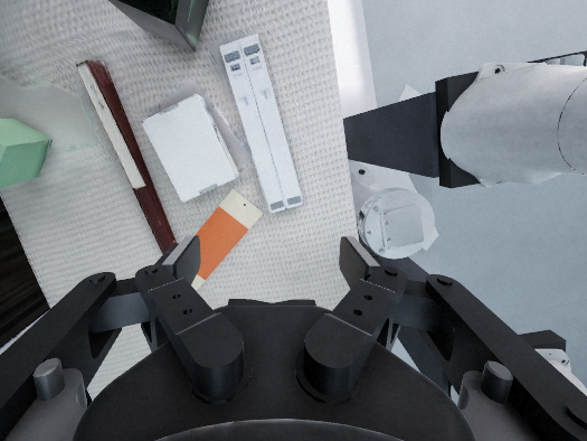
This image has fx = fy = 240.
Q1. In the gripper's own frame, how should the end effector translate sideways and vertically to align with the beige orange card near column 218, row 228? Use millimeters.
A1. Left: 88 mm; down: 87 mm

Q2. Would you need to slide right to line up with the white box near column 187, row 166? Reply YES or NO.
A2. NO

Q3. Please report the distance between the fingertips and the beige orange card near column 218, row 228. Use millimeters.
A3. 283 mm

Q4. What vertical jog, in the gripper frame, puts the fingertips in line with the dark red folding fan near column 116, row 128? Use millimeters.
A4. Up: 83 mm

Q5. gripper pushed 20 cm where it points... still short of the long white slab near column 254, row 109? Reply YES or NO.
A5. YES

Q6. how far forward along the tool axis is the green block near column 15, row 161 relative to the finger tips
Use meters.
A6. 0.205 m

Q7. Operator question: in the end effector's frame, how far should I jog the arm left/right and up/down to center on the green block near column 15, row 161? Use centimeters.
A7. Left: 36.7 cm; up: 3.5 cm

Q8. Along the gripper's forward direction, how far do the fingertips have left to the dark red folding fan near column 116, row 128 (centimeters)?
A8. 23.7 cm

